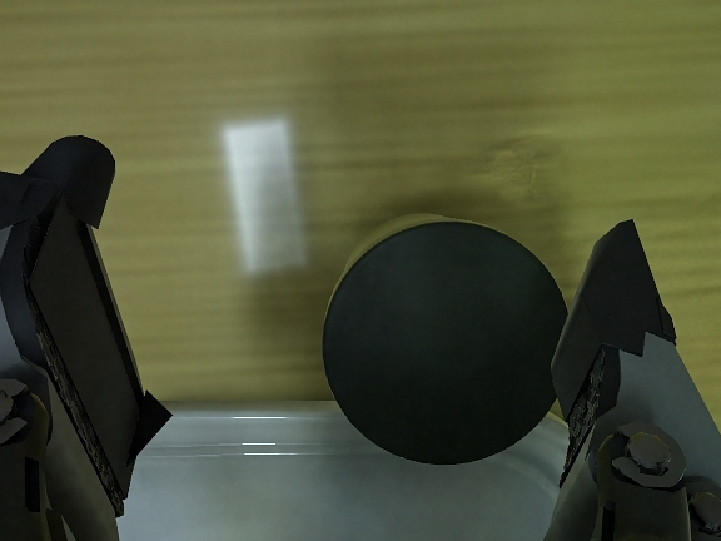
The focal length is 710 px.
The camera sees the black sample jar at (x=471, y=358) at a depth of 17.5 cm.
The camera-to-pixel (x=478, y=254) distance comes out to 17.2 cm.
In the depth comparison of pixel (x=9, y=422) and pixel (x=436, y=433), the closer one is pixel (x=9, y=422).
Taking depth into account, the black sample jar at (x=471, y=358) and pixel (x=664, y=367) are 7.5 cm apart.
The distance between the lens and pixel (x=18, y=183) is 9.2 cm.
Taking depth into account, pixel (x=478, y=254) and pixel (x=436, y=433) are 4.7 cm apart.
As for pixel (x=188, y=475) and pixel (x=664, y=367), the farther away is pixel (x=188, y=475).
